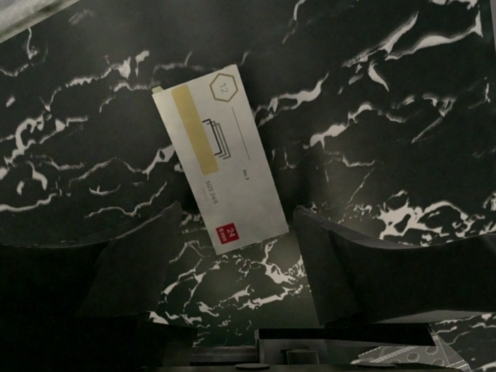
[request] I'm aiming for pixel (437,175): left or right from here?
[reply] right
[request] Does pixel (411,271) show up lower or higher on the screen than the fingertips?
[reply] lower
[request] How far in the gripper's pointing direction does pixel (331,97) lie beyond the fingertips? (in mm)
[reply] 63
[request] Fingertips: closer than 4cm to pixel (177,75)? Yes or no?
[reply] no
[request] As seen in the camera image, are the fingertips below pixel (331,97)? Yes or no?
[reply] yes
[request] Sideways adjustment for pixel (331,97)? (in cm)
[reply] right 7.0
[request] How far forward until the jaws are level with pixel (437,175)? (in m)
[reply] 0.024
